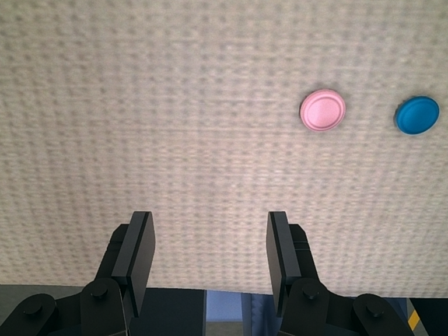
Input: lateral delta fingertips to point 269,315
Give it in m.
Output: 0.074 metres right
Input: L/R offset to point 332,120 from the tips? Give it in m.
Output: 0.084 metres right
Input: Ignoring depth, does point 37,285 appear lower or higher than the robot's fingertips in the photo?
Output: lower
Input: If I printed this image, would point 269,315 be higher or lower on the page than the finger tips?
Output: lower
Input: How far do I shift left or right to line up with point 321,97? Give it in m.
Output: 0.073 metres right
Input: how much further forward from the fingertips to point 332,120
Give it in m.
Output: 0.122 metres
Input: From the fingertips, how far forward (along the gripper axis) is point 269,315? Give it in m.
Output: 0.224 metres
